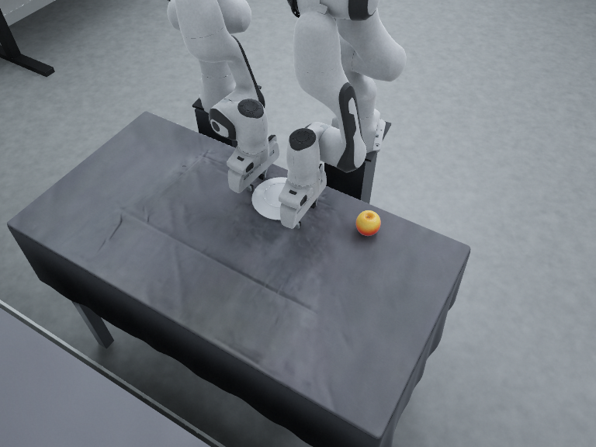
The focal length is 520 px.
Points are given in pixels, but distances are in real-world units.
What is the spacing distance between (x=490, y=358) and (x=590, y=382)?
1.231 feet

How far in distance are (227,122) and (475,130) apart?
1969mm

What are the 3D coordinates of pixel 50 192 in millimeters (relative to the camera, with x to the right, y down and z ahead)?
(-758, -94, 1589)

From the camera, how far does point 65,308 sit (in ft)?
7.256

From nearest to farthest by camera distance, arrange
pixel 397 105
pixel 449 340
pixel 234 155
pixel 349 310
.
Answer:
pixel 349 310 < pixel 234 155 < pixel 449 340 < pixel 397 105

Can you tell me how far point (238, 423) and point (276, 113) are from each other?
1797mm

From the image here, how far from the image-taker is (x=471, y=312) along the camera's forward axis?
219.8 cm

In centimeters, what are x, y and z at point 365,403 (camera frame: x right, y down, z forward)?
(15.3, 40.5, 117.1)

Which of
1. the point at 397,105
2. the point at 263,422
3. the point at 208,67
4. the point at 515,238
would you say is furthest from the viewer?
the point at 397,105

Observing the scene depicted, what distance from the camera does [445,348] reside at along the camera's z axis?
209.3 cm

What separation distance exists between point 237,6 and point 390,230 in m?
0.797

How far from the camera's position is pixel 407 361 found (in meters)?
1.235

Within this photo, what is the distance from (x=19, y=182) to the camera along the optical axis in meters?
2.691

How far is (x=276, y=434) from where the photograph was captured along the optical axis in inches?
73.81

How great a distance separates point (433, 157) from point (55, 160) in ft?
6.696

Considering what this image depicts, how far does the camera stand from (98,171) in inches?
64.84

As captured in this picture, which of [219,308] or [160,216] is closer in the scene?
[219,308]

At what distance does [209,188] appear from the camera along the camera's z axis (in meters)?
1.601

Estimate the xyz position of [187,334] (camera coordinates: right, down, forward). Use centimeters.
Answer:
(-28.0, 28.2, 131.4)

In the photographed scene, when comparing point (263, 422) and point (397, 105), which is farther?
point (397, 105)

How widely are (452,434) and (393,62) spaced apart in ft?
4.343

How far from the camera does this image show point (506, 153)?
2.832 metres

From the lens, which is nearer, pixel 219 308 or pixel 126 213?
pixel 219 308
